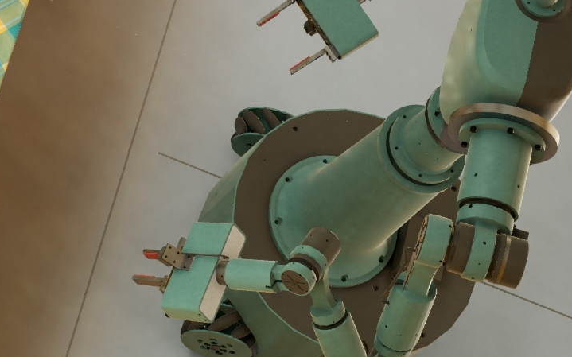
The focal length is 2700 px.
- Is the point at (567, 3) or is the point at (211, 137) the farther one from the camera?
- The point at (211, 137).
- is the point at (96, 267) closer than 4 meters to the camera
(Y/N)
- N.
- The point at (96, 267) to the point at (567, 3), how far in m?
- 1.34 meters.
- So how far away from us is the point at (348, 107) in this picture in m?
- 5.35 meters.
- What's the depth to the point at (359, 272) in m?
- 4.91 meters.
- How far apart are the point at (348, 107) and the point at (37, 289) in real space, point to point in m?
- 0.77 meters.
